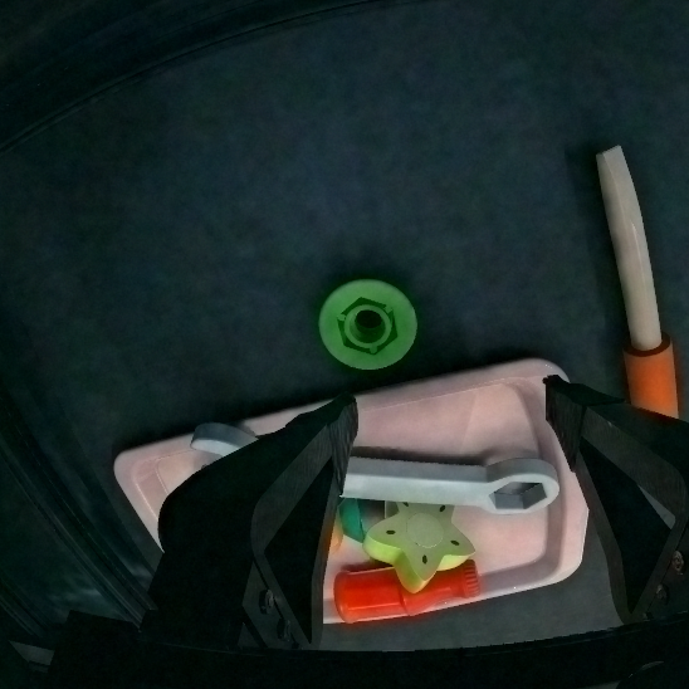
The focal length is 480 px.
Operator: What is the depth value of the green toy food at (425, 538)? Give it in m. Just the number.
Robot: 0.192
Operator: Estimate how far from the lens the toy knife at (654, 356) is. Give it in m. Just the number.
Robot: 0.152
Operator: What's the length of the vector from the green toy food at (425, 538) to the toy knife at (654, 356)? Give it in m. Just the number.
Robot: 0.120
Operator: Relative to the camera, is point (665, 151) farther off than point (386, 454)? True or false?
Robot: false
